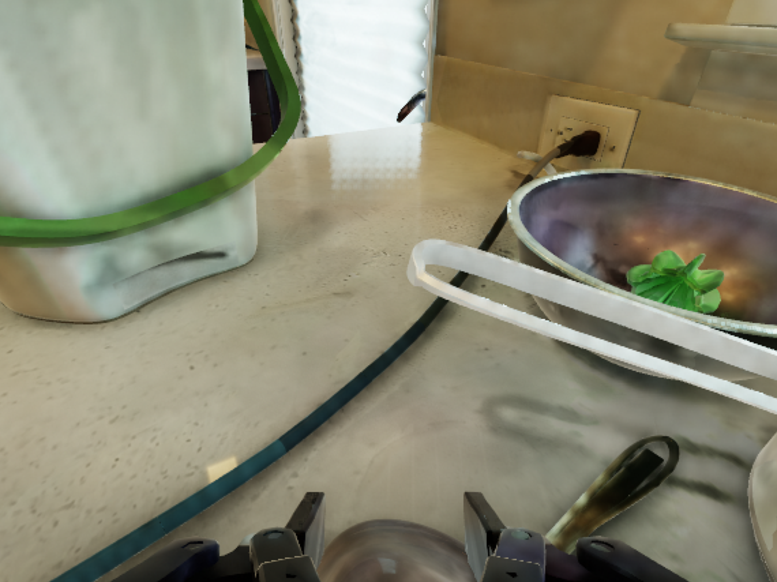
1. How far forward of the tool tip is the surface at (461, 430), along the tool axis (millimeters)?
Approximately 62 mm.
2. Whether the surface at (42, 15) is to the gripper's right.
No
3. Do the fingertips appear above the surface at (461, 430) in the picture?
No.
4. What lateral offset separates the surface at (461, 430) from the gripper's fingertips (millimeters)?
It's 36 mm to the right.
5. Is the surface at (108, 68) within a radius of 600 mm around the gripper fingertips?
Yes
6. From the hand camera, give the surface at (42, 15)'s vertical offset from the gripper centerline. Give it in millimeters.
Shift 225 mm up to line up.
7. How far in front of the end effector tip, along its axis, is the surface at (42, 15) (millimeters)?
19 mm along the approach axis.
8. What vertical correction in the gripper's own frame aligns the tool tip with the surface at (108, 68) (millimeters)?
The gripper should go 217 mm up.
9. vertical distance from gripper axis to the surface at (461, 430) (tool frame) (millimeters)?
Target offset 21 mm up.
